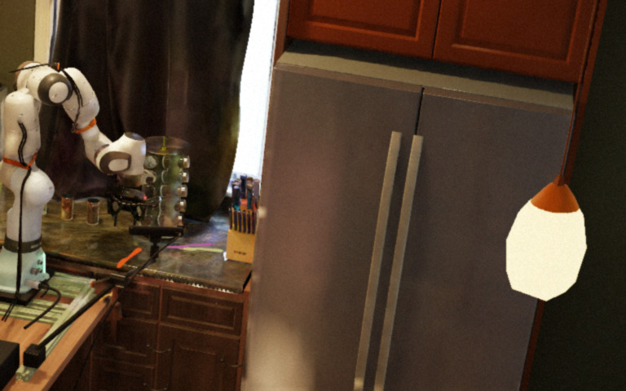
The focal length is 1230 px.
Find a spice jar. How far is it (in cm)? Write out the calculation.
Position in the image: (66, 216)
Endpoints: (67, 193), (67, 220)
Apparent span = 220 − 193 = 27 px
Physical span ≈ 10.0 cm
Distance = focal length × physical span ÷ apparent span = 1230 × 10.0 ÷ 27 = 455.6 cm
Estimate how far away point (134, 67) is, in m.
4.590
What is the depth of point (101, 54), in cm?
464.8
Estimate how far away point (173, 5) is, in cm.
452.7
